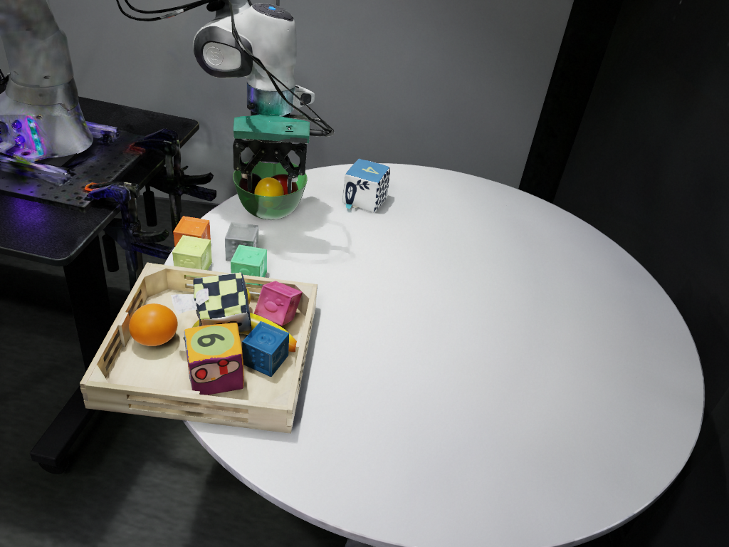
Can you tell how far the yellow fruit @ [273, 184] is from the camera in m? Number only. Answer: 1.27
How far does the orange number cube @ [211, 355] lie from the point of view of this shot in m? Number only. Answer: 0.92
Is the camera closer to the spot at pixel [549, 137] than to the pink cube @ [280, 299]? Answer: No
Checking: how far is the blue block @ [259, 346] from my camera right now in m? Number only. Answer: 0.98
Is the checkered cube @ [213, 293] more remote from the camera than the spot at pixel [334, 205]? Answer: No
